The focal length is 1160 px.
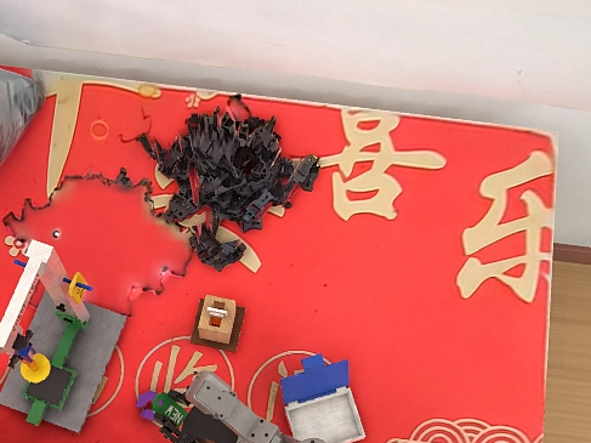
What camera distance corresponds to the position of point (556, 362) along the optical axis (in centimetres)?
256.3

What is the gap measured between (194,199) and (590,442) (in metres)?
1.210

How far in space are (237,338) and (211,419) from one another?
23.7 centimetres

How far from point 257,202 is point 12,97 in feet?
1.335

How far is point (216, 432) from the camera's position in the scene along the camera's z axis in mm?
1503

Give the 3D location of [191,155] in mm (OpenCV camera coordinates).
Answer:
(-162, -101, 1800)

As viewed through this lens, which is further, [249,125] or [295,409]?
[249,125]

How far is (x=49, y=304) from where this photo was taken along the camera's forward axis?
1.739 m

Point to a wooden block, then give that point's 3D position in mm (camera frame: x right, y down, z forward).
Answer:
(231, 339), at (-96, 176, 1738)

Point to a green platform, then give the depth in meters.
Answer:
(37,391), 1.676 meters

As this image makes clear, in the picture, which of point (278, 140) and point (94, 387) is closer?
point (94, 387)

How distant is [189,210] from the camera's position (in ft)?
5.896

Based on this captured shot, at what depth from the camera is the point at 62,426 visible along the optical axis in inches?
66.24

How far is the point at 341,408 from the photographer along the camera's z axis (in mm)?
1714

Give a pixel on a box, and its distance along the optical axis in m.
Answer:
(311,419), 1.707 m

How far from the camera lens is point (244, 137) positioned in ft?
5.860

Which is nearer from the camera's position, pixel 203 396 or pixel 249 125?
pixel 203 396

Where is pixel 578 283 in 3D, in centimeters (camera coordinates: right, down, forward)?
(63.4, 13.9, 262.2)

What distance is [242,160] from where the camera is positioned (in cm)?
180.6

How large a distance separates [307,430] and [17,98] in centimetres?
67.0
